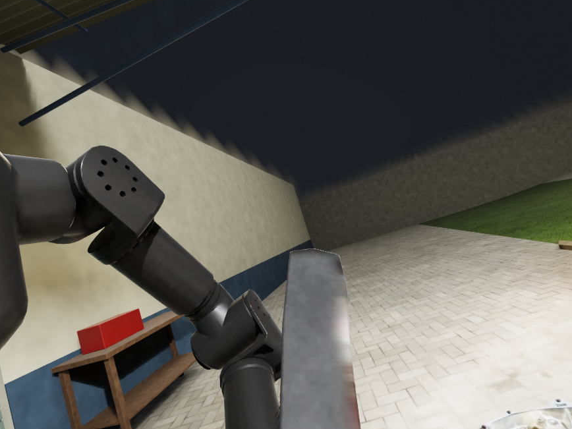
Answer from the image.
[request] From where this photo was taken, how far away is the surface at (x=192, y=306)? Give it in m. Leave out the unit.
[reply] 0.490
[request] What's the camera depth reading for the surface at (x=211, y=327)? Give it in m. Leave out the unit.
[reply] 0.503
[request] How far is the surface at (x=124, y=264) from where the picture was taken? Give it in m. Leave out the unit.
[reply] 0.433
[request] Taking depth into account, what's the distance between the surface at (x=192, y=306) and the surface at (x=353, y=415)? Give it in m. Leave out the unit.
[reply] 0.433
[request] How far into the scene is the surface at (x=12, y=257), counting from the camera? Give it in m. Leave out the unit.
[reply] 0.292
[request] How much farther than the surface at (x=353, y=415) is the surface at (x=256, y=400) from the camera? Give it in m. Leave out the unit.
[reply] 0.311
